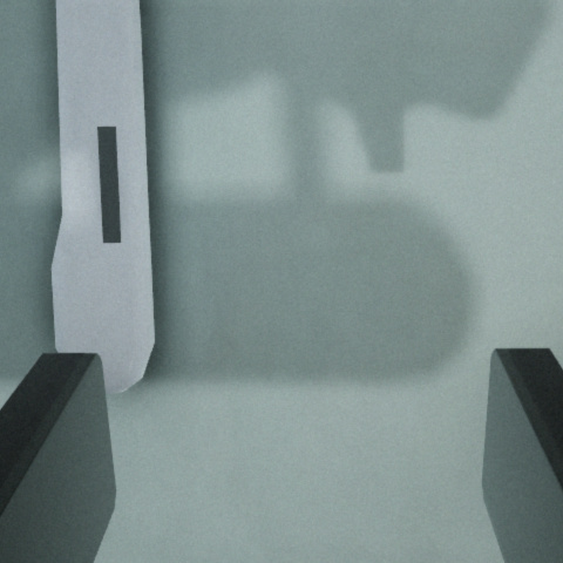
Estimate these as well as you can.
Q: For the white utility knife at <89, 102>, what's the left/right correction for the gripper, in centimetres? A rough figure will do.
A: 4 centimetres to the left
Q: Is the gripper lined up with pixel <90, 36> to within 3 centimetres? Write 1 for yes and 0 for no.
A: 0
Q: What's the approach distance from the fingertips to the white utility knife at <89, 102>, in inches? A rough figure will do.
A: roughly 3 inches
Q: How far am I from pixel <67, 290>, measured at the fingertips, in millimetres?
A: roughly 80 millimetres
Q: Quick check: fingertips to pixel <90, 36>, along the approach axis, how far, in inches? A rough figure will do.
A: roughly 3 inches
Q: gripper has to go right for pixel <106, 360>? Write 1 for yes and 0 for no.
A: 0
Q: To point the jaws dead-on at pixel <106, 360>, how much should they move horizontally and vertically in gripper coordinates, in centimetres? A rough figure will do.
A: 4 centimetres to the left, 2 centimetres down
